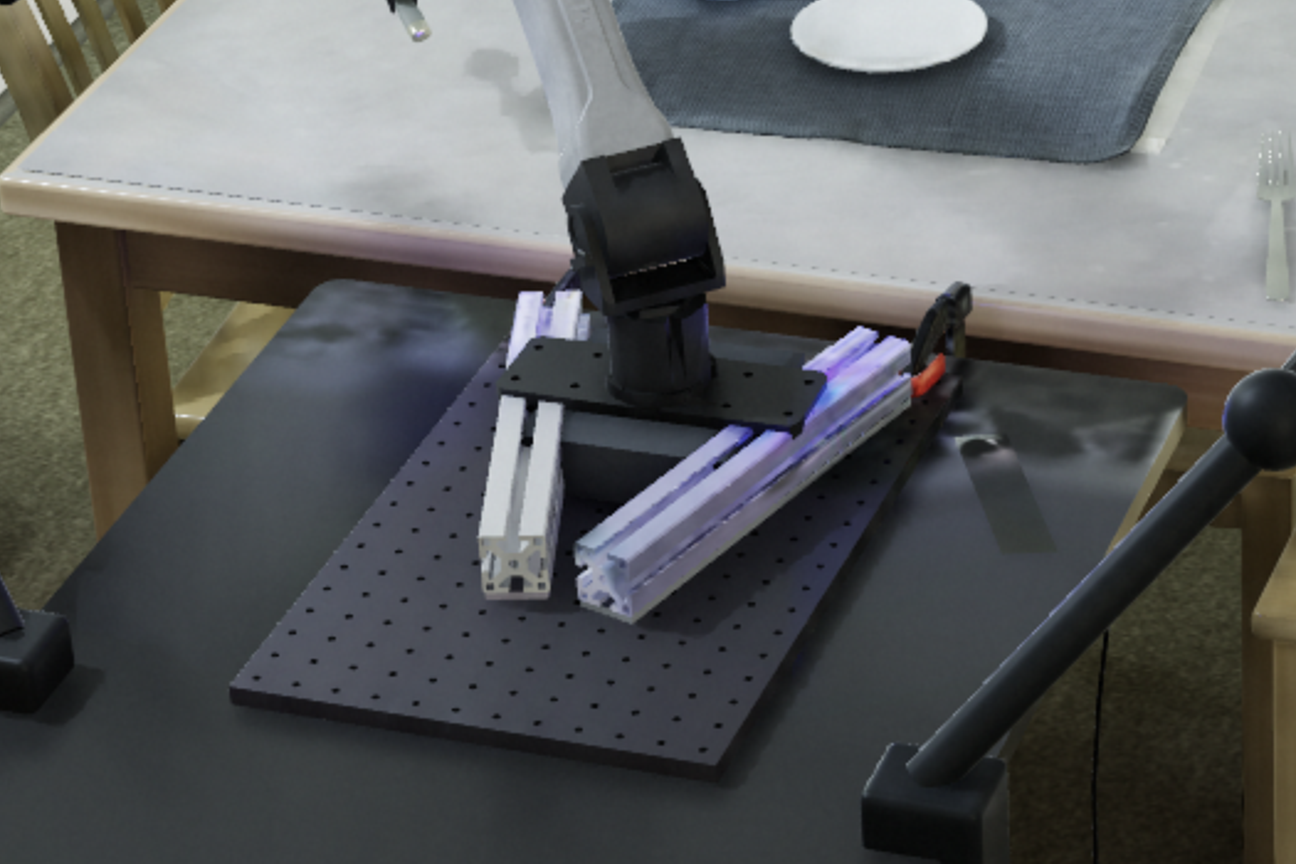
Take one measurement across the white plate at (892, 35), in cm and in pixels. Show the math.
True size ≈ 14.0 cm
Opposite edges: (792, 27), (987, 27)
Size in pixels = 987 - 792 = 195 px
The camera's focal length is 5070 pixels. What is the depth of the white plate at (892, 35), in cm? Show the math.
Distance from the camera = focal length × true size / size in pixels = 5070 × 14.0 / 195 = 364.0 cm
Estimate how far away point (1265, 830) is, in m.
3.872
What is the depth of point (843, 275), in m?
3.334
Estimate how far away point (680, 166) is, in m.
3.100
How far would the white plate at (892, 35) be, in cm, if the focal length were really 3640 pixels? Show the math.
Distance from the camera = focal length × true size / size in pixels = 3640 × 14.0 / 195 = 261.3 cm
